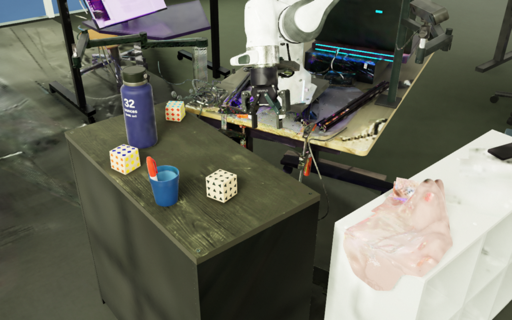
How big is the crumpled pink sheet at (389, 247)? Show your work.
Actual size ≈ 33.9 cm
Opposite edges: (360, 278), (444, 192)
Apparent size = √((444 - 360)² + (278 - 192)²) = 120 px
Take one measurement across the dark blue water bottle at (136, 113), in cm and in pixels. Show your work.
Actual size ≈ 8.9 cm
Opposite edges: (124, 115), (154, 112)
Apparent size = √((154 - 124)² + (115 - 112)²) = 30 px
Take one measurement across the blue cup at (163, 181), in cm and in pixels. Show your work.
Actual size ≈ 10.4 cm
Opposite edges: (163, 165), (163, 206)
Apparent size = 206 - 165 = 41 px
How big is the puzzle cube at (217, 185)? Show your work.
Actual size ≈ 7.8 cm
Opposite edges: (206, 186), (236, 185)
Apparent size = √((236 - 206)² + (186 - 185)²) = 30 px
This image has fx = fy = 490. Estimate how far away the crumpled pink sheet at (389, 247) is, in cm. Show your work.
Distance = focal length · actual size / apparent size = 490 · 33.9 / 120 = 138.4 cm
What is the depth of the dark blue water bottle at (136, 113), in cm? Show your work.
Distance = focal length · actual size / apparent size = 490 · 8.9 / 30 = 145.4 cm
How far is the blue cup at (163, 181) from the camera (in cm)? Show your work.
Distance = focal length · actual size / apparent size = 490 · 10.4 / 41 = 124.3 cm
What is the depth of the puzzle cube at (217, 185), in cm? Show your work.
Distance = focal length · actual size / apparent size = 490 · 7.8 / 30 = 127.4 cm
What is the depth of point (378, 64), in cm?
198.1
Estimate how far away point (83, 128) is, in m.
1.596
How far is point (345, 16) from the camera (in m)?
1.947
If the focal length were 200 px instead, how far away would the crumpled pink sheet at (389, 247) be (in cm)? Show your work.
Distance = focal length · actual size / apparent size = 200 · 33.9 / 120 = 56.5 cm
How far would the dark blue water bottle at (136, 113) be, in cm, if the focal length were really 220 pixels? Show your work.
Distance = focal length · actual size / apparent size = 220 · 8.9 / 30 = 65.3 cm
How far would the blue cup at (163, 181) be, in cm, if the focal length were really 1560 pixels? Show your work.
Distance = focal length · actual size / apparent size = 1560 · 10.4 / 41 = 395.7 cm
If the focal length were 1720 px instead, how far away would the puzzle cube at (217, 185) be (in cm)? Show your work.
Distance = focal length · actual size / apparent size = 1720 · 7.8 / 30 = 447.2 cm
